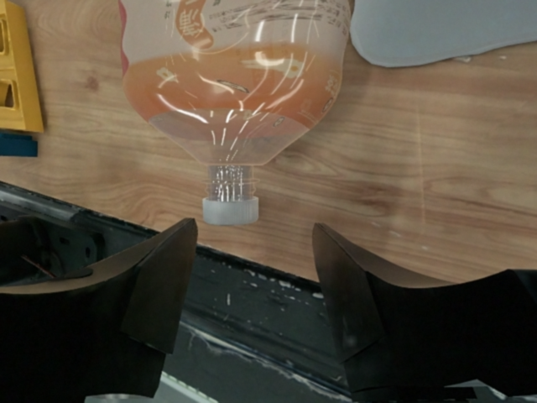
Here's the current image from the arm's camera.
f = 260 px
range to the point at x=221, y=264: 20.2 cm
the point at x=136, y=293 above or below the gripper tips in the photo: Below
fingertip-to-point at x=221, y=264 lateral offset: 2.8 cm left
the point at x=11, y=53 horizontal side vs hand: Left
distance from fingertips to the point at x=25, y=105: 27.0 cm
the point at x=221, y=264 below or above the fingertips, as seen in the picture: Below
